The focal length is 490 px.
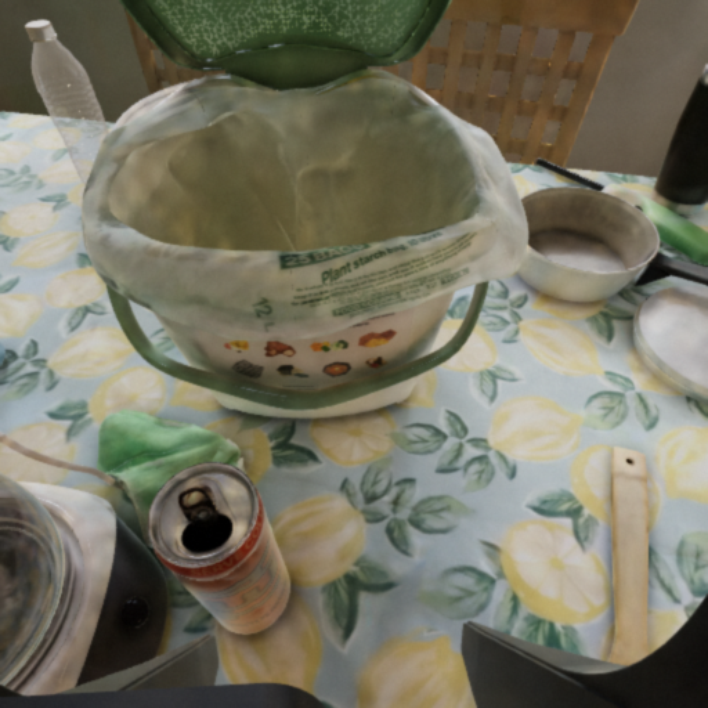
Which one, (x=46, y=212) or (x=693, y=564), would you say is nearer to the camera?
(x=693, y=564)

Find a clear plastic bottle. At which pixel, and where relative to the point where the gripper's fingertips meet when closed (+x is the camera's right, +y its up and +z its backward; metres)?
(62, 103), offset (-0.361, 0.399, -0.475)

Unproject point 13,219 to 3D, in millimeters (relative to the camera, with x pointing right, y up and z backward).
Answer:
(-465, 184, -674)

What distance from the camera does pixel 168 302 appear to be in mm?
315

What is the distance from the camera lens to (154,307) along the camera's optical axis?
12.73 inches

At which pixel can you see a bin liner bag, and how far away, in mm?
(197, 206), 426 mm

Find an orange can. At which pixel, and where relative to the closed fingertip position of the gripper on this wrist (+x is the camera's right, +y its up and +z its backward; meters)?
(245, 588), offset (-0.057, -0.046, -0.130)

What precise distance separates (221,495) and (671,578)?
13.42 inches

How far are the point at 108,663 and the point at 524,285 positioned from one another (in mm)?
522

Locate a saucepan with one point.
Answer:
[584, 267]

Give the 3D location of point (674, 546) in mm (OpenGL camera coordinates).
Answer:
(250, -151, -386)

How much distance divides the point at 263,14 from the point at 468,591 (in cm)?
46.2

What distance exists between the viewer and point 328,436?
0.452m

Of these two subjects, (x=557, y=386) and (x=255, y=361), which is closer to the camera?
(x=255, y=361)

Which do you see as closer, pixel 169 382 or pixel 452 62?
pixel 169 382

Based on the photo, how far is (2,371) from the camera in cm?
50.4

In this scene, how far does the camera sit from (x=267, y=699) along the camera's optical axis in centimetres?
3.6

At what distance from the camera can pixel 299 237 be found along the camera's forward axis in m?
0.451

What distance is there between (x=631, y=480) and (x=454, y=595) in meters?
0.181

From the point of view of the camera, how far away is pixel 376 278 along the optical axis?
301 millimetres

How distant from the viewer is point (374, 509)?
408mm
